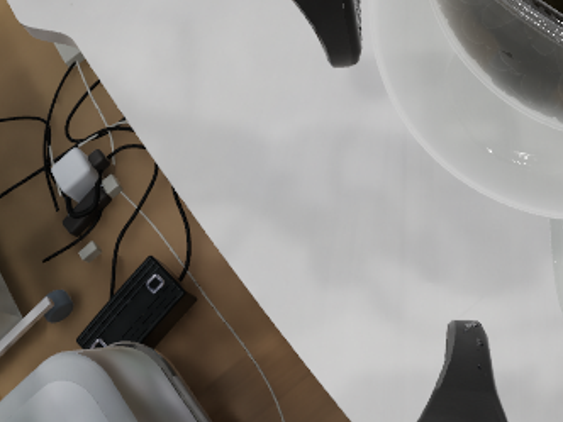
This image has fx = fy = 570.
The z-distance from the camera to the clear coffee cup at <543, 95> is 7.9 cm.
Seen from the camera, of pixel <221, 133> and pixel <467, 365> the further one is pixel <221, 133>.
The Euclidean distance from the black box at <161, 302> to pixel <467, 365> measures 94.3 cm.
As for pixel <39, 127> and the black box at <161, 302>, the farther away is pixel <39, 127>.
